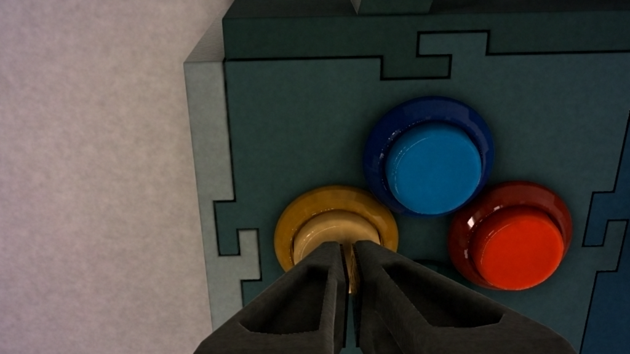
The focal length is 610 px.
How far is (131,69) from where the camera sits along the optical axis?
0.226m

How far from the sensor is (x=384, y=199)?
0.512 ft

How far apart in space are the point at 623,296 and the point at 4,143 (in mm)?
224

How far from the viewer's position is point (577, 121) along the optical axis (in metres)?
0.153

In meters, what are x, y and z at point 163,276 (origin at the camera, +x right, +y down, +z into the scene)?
(-0.066, 0.043, 0.265)

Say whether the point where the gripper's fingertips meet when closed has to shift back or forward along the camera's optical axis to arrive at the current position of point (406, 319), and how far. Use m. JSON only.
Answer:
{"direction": "back", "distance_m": 0.048}

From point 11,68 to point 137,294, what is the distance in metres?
0.107

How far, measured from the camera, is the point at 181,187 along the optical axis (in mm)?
247

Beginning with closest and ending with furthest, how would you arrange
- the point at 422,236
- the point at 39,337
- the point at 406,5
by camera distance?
the point at 406,5, the point at 422,236, the point at 39,337

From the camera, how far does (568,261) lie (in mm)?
170

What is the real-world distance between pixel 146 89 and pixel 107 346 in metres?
0.126

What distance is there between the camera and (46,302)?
0.269m

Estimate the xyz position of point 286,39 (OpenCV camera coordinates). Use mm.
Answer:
(-7, -32, 142)

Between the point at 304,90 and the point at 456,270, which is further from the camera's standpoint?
the point at 456,270

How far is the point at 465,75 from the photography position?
0.147m

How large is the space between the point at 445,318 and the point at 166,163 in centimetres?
15.8

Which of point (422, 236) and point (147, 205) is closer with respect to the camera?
point (422, 236)

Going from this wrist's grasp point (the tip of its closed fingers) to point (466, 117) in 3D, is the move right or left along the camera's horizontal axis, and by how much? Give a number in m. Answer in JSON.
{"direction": "right", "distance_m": 0.029}

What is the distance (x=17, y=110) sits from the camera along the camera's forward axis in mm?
232

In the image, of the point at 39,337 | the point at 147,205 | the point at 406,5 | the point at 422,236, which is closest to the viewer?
the point at 406,5

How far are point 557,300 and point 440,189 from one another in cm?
5.8

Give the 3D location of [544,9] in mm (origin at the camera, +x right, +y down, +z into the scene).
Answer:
(54, -39, 143)

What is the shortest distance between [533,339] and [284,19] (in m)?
0.088

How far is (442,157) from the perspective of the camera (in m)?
0.145

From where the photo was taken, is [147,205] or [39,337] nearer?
[147,205]

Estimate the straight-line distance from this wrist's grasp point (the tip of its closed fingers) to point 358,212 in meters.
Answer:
0.015

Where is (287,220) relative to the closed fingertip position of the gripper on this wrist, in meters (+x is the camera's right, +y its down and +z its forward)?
(-0.015, -0.011, 0.009)
